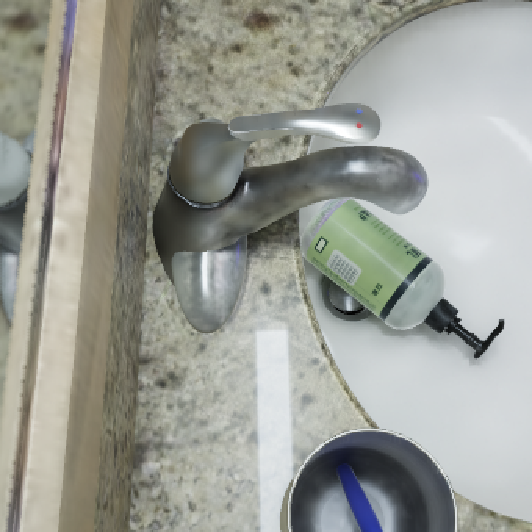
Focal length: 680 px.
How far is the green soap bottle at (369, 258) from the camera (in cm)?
56.7
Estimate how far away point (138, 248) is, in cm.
45.2
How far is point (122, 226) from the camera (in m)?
0.409
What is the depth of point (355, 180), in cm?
40.8
